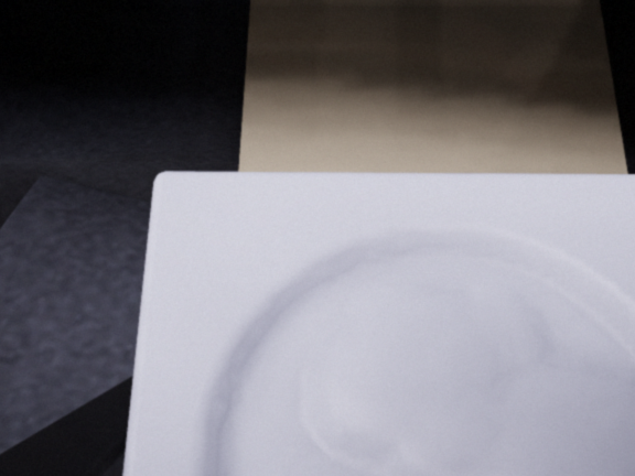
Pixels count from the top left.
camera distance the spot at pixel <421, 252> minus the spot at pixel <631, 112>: -0.151 m
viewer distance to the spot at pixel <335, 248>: 0.088 m
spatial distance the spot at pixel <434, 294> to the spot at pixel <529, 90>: 0.147 m
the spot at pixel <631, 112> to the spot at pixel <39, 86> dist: 0.146 m
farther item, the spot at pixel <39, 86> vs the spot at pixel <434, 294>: the spot at pixel <39, 86>
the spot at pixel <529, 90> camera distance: 0.223 m
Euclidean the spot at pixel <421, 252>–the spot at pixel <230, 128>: 0.159 m
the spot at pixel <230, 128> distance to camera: 0.243 m
